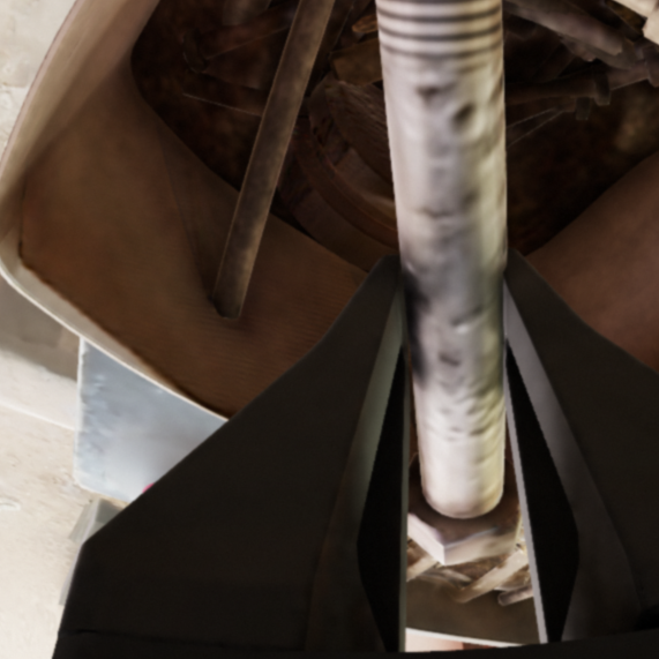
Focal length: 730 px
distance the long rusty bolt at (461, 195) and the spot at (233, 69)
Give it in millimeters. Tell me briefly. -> The 3D distance between the long rusty bolt at (461, 195) and the spot at (233, 69) comes to 98mm.
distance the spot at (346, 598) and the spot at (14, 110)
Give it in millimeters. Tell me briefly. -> The 3D distance between the spot at (346, 598) and the spot at (14, 110) comes to 1442mm.
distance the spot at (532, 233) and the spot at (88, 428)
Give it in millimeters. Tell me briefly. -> The 3D distance between the spot at (532, 233) and the spot at (88, 428) comes to 254mm.
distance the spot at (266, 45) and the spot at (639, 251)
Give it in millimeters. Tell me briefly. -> The 3D distance between the spot at (266, 45) and the spot at (639, 251) comes to 106mm.
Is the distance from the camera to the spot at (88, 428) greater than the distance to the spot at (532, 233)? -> yep
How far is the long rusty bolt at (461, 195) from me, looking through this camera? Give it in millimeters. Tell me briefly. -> From where the picture was taken, the long rusty bolt at (461, 195) is about 90mm away.
